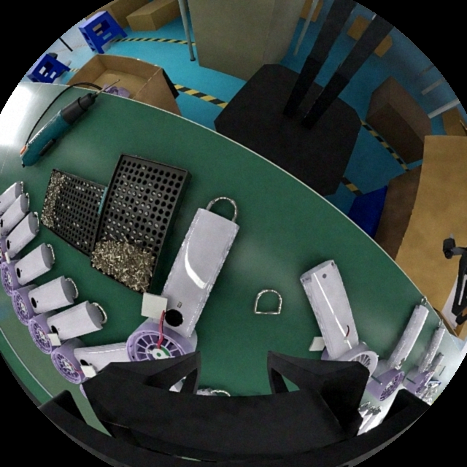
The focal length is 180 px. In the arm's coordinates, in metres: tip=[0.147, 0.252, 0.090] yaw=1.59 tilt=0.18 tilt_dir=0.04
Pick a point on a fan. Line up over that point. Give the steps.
Fan: pixel (183, 302)
Where the gripper would land: (233, 312)
Error right in the image ≈ -0.043 m
Error up in the image ≈ 0.027 m
Image right, in the arm's axes = (cos(yaw), sin(yaw)) = (cos(1.59), sin(1.59)) = (-0.019, 1.000)
Image up, in the arm's axes = (-sin(yaw), cos(yaw)) = (-1.000, -0.019)
Move = error right × image right + error up × image up = -0.043 × (-0.019, 1.000) + 0.027 × (-1.000, -0.019) = (-0.026, -0.044) m
Goal = tip + move = (0.147, 0.252) + (-0.026, -0.044) = (0.121, 0.208) m
Length of the move = √((-0.026)² + (-0.044)²) = 0.051 m
Lined up before moving (within 0.02 m)? 0.051 ≥ 0.02, so no
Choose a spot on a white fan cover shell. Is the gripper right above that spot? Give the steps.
White fan cover shell: pixel (327, 287)
Where the gripper would land: (233, 312)
Error right in the image ≈ 0.091 m
Error up in the image ≈ 0.034 m
Image right, in the arm's axes = (cos(yaw), sin(yaw)) = (cos(1.59), sin(1.59)) = (-0.019, 1.000)
Image up, in the arm's axes = (-sin(yaw), cos(yaw)) = (-1.000, -0.019)
Move = error right × image right + error up × image up = 0.091 × (-0.019, 1.000) + 0.034 × (-1.000, -0.019) = (-0.036, 0.090) m
Goal = tip + move = (0.147, 0.252) + (-0.036, 0.090) = (0.111, 0.342) m
Length of the move = √((-0.036)² + 0.090²) = 0.097 m
Lined up (within 0.02 m)? 0.097 ≥ 0.02, so no
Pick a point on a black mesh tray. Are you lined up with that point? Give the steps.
Black mesh tray: pixel (127, 211)
Where the gripper would land: (233, 312)
Error right in the image ≈ -0.110 m
Error up in the image ≈ 0.107 m
Image right, in the arm's axes = (cos(yaw), sin(yaw)) = (cos(1.59), sin(1.59)) = (-0.019, 1.000)
Image up, in the arm's axes = (-sin(yaw), cos(yaw)) = (-1.000, -0.019)
Move = error right × image right + error up × image up = -0.110 × (-0.019, 1.000) + 0.107 × (-1.000, -0.019) = (-0.105, -0.112) m
Goal = tip + move = (0.147, 0.252) + (-0.105, -0.112) = (0.042, 0.140) m
Length of the move = √((-0.105)² + (-0.112)²) = 0.154 m
Lined up (within 0.02 m)? 0.154 ≥ 0.02, so no
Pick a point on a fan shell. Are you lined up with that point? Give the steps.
Fan shell: pixel (413, 327)
Where the gripper would land: (233, 312)
Error right in the image ≈ 0.295 m
Error up in the image ≈ -0.069 m
Image right, in the arm's axes = (cos(yaw), sin(yaw)) = (cos(1.59), sin(1.59)) = (-0.019, 1.000)
Image up, in the arm's axes = (-sin(yaw), cos(yaw)) = (-1.000, -0.019)
Move = error right × image right + error up × image up = 0.295 × (-0.019, 1.000) + (-0.069) × (-1.000, -0.019) = (0.063, 0.296) m
Goal = tip + move = (0.147, 0.252) + (0.063, 0.296) = (0.210, 0.548) m
Length of the move = √(0.063² + 0.296²) = 0.303 m
Lined up (within 0.02 m)? 0.303 ≥ 0.02, so no
